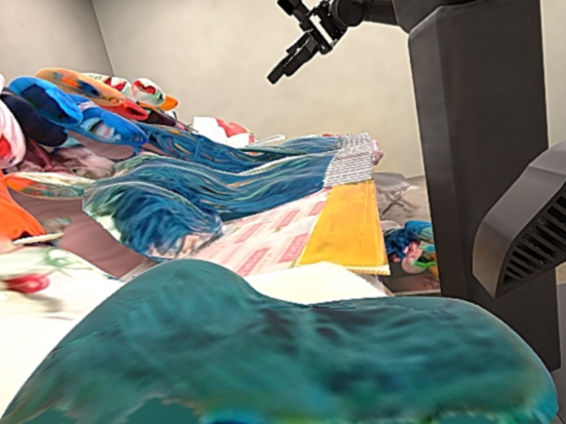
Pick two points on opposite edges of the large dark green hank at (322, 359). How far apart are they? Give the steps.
True size ≈ 17.7 cm
Edge pixels: (1, 417), (508, 326)
Size in pixels = √((508 - 1)² + (417 - 326)²) = 515 px
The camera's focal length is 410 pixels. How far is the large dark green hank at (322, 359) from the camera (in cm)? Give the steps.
Distance = focal length × true size / size in pixels = 410 × 17.7 / 515 = 14.1 cm
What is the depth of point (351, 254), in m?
0.307
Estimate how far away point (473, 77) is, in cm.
54.6
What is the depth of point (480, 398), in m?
0.112
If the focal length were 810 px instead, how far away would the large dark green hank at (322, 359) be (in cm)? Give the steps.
Distance = focal length × true size / size in pixels = 810 × 17.7 / 515 = 27.8 cm
